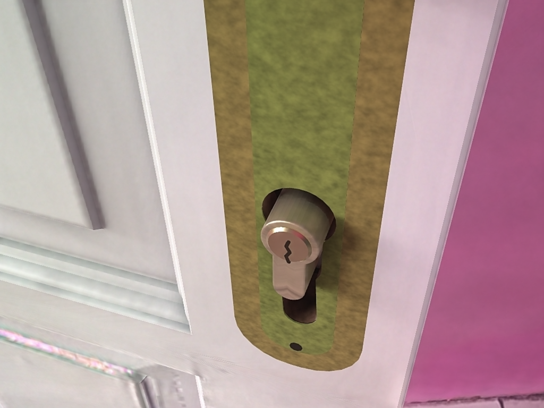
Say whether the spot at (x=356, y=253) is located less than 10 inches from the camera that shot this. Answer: yes
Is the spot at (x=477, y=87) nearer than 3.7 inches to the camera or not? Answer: no
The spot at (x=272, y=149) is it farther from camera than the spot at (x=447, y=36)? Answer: yes
